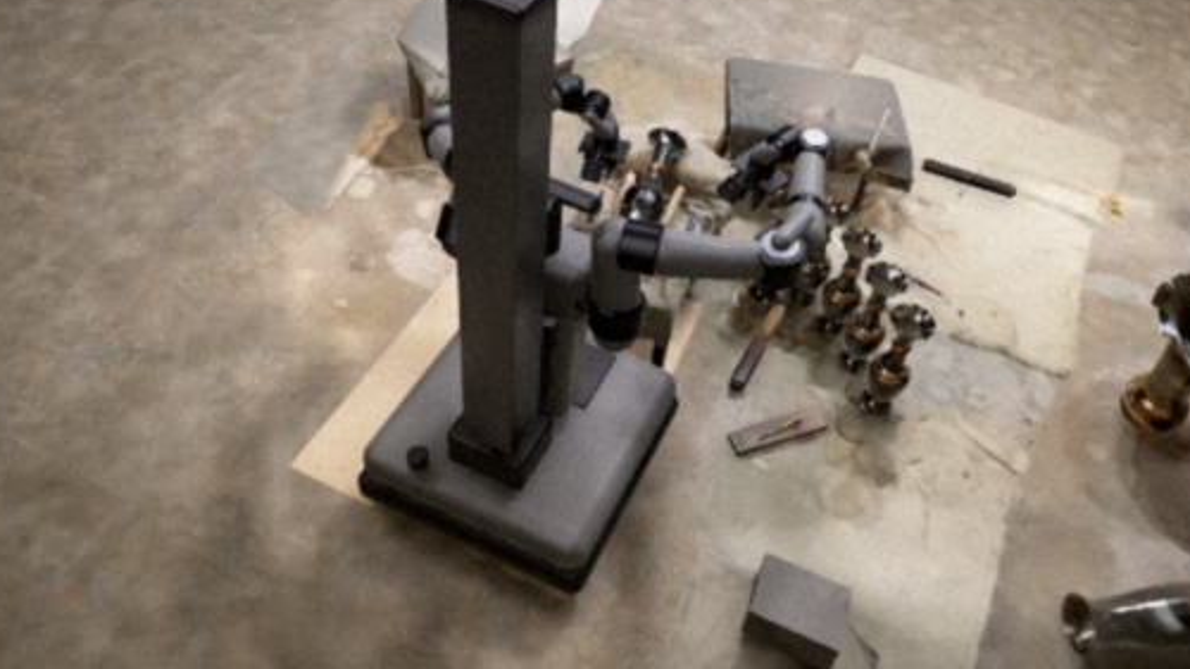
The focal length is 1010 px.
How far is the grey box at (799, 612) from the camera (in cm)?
184.8
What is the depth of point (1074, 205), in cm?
295.0
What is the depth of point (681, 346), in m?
2.390
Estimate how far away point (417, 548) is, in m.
1.957
